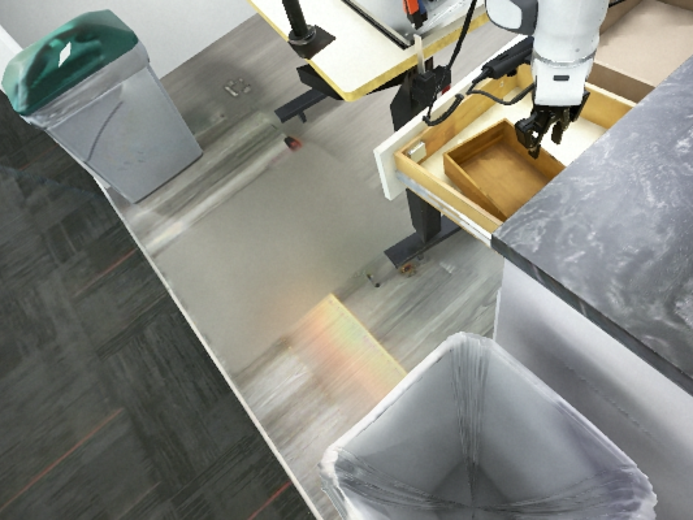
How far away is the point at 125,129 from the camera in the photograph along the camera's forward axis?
200.8 cm

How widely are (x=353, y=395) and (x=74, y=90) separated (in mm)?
1567

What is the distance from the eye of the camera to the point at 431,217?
60.53 inches

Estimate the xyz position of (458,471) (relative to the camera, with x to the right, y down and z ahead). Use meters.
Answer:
(0.321, 0.605, 1.310)

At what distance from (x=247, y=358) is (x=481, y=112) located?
1.197 metres

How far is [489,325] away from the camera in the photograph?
61.90 inches

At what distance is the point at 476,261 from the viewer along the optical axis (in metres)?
1.705

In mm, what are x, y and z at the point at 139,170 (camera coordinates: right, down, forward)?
(-981, -424, 2175)

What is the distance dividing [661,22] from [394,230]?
105.0 centimetres

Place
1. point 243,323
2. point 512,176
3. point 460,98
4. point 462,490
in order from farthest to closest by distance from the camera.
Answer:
point 243,323, point 462,490, point 512,176, point 460,98

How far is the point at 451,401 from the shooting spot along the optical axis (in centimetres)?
100.4

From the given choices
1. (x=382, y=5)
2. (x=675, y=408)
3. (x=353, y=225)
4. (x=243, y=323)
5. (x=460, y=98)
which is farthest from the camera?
(x=353, y=225)

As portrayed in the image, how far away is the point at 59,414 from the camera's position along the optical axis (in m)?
1.794

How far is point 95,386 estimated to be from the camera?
5.967 ft

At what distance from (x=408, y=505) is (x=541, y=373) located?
1.622 feet

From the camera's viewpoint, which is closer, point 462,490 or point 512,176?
point 512,176

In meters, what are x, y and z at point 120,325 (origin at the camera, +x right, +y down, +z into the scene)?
(-0.959, 0.278, 1.943)

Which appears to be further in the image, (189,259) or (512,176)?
(189,259)

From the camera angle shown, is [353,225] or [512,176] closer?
[512,176]

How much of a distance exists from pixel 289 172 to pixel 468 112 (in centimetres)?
128.5

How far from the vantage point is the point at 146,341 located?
73.70 inches

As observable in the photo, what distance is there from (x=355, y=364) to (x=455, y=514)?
21.75 inches

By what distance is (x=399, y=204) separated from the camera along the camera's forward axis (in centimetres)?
192.1
